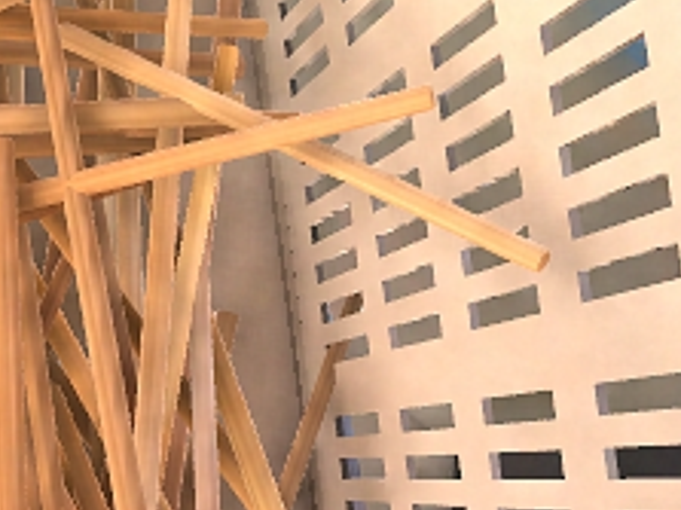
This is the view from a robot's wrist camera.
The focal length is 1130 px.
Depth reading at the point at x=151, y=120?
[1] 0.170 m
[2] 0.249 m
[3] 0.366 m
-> [2] 0.249 m
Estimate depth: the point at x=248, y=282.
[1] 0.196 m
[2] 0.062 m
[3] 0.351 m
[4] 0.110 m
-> [3] 0.351 m
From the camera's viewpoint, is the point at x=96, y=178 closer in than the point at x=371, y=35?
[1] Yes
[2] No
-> [1] Yes
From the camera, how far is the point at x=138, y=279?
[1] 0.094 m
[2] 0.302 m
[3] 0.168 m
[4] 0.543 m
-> [2] 0.302 m
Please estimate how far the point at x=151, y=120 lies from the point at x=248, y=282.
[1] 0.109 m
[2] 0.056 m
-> [1] 0.109 m
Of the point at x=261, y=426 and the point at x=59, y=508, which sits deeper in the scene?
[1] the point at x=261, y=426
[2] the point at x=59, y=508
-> [1] the point at x=261, y=426
